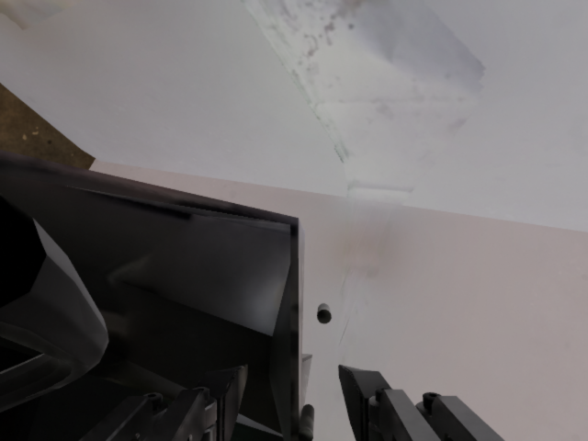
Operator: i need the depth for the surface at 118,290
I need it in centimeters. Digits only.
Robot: 22.0
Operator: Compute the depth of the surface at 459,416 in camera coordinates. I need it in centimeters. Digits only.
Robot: 7.9
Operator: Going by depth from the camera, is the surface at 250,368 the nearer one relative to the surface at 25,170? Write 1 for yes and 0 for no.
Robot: 0
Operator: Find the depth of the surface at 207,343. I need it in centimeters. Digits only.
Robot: 22.1
